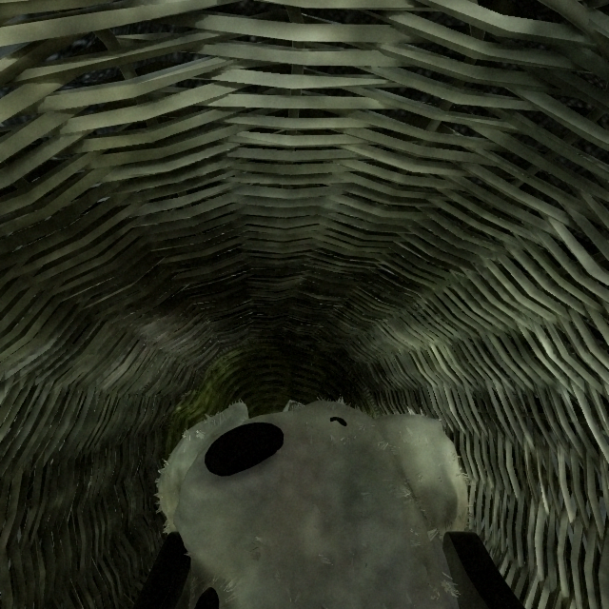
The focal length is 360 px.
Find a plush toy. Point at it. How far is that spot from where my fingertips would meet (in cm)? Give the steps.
Where the fingertips would meet: at (322, 551), depth ≈ 8.6 cm
Plush toy: at (265, 502), depth ≈ 6.6 cm
Forward = object depth − fingertip depth = 6.6 − 8.6 = -2.0 cm
Right of the fingertips ≈ -1.1 cm
Down from the fingertips ≈ -2.2 cm
Distance = √(forward² + right² + down²) = √((-2.0)² + (-1.1)² + (-2.2)²) = 3.2 cm
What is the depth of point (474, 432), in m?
0.205
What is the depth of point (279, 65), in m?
0.079
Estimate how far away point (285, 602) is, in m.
0.058
